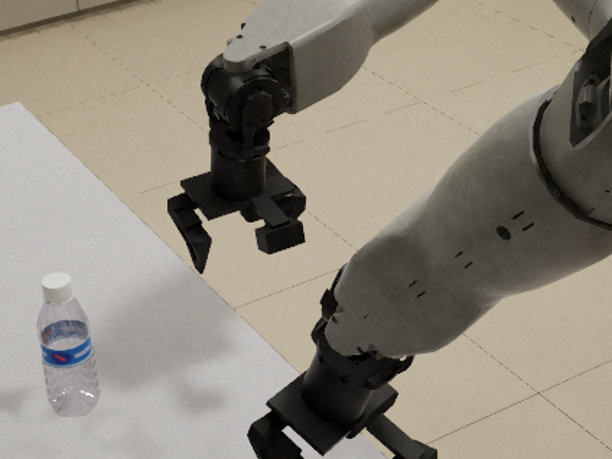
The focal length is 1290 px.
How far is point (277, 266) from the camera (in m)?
3.024
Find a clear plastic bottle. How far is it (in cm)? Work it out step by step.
Pixel: (68, 387)
Endpoints: (41, 362), (95, 354)
Span in pixels = sqrt((95 - 41)**2 + (362 - 354)**2) = 55 px
Actual span ~ 5.7 cm
Depth = focal length * actual span / span in pixels = 1290 * 5.7 / 55 = 133.7 cm
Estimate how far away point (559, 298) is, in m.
2.832
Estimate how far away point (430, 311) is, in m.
0.882
